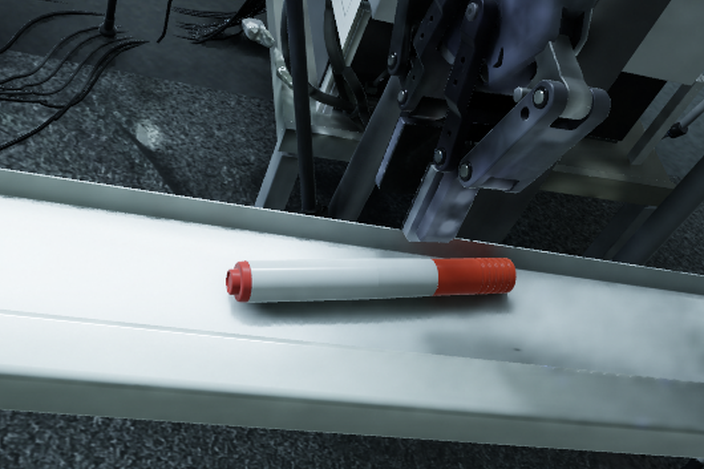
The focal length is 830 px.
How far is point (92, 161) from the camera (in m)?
1.24
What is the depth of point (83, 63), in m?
1.36
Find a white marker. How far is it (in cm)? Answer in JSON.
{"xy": [334, 281], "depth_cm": 35.2}
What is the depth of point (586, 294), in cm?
42.1
